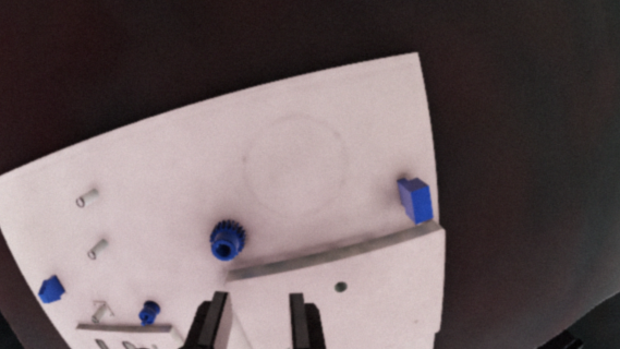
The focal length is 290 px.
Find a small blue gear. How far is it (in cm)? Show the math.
Pixel: (225, 237)
Endpoints: (211, 232), (243, 248)
Size in the image = √((243 - 211)² + (248 - 232)²) = 36 px
Actual size ≈ 2.2 cm
Distance = focal length × actual size / size in the image = 290 × 2.2 / 36 = 17.7 cm
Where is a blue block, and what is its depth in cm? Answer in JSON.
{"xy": [411, 194], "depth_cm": 14.8}
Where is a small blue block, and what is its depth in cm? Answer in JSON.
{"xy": [49, 286], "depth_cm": 18.1}
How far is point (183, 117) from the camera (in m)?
0.166
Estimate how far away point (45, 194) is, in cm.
17.8
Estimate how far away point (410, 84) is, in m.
0.161
